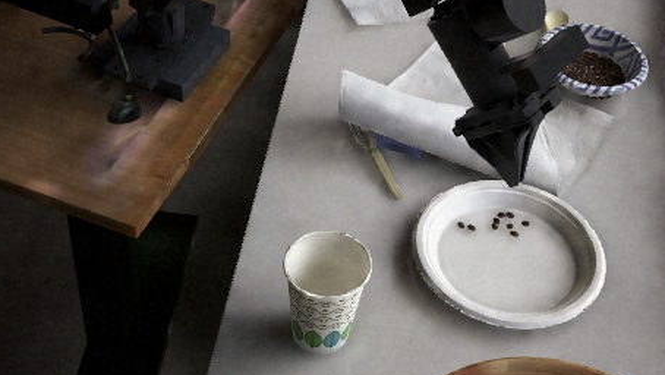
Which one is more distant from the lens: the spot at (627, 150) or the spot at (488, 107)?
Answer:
spot at (627, 150)
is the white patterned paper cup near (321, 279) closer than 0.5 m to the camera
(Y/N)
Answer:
N
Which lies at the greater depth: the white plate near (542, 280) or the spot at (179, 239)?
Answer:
spot at (179, 239)
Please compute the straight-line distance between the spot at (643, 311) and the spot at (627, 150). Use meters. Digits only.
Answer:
0.27
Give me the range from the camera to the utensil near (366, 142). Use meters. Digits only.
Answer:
1.36
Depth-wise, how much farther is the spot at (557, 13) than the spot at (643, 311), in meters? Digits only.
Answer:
0.37
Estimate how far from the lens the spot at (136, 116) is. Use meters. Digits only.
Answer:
1.38
